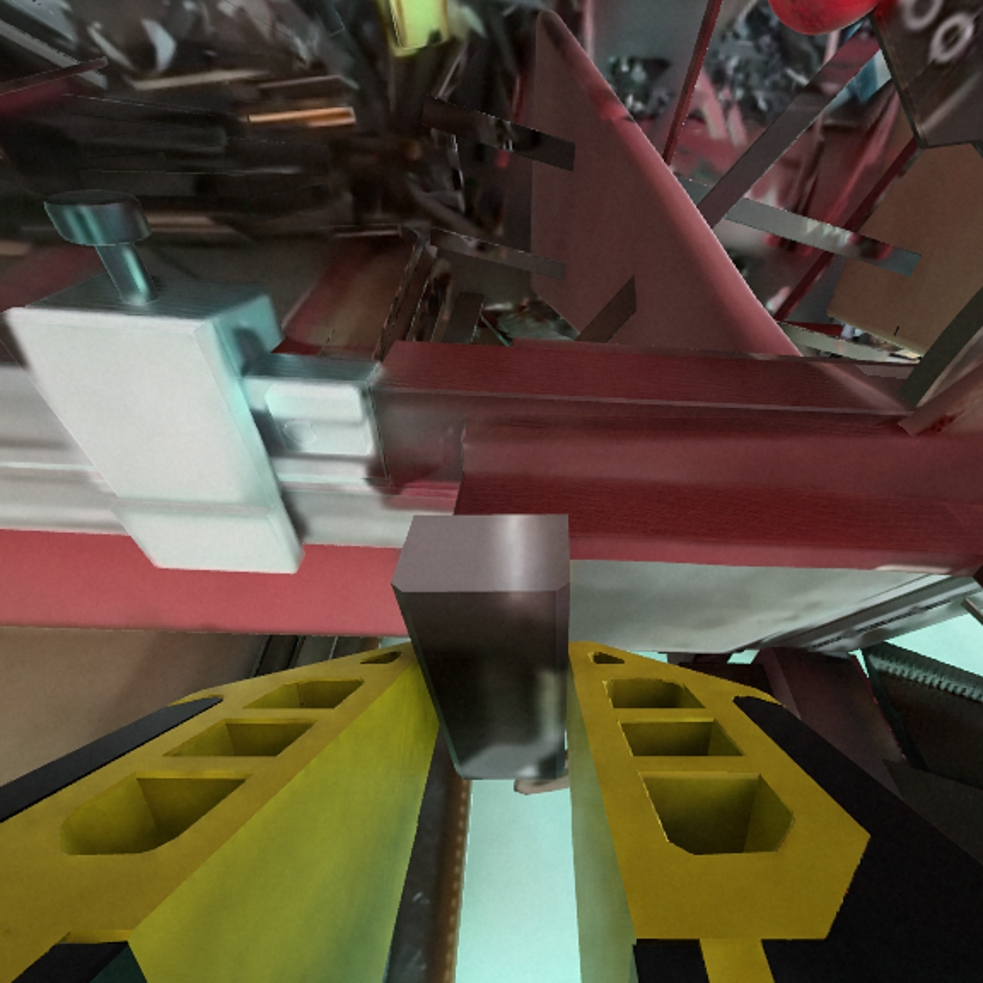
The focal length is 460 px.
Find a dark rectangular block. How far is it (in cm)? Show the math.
Location: (476, 572)
Edge pixels: (413, 646), (567, 646)
Size in pixels = 567 - 413 = 154 px
True size ≈ 2.3 cm
Depth = focal length * true size / size in pixels = 460 * 2.3 / 154 = 6.9 cm
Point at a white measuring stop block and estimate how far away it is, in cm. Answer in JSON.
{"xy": [123, 342], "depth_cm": 11.5}
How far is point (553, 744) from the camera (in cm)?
9.0
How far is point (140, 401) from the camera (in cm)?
12.6
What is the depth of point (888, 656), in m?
0.24
